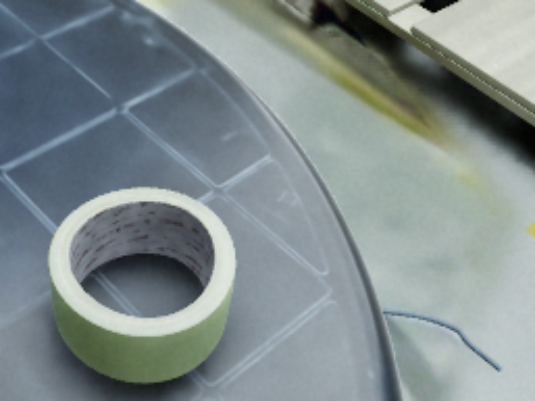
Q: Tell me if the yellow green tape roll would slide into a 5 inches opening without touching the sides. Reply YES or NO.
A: YES
